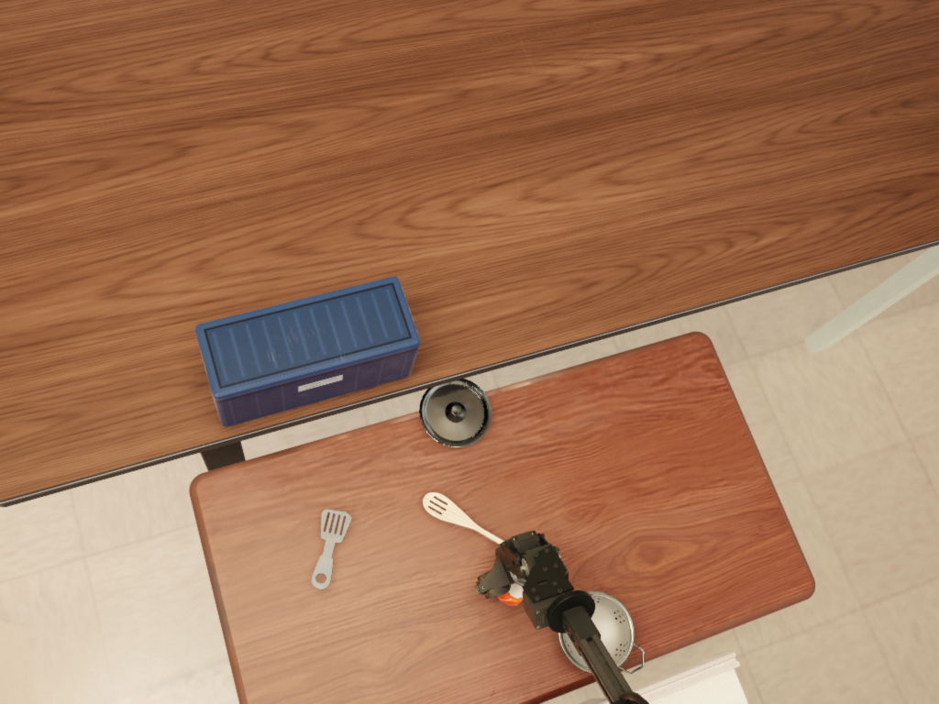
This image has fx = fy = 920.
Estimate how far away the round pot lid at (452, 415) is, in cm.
125.2
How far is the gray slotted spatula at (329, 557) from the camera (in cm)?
111.5
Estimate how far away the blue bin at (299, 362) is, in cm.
100.2
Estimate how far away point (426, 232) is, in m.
1.22
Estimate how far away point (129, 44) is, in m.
1.25
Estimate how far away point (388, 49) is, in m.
1.32
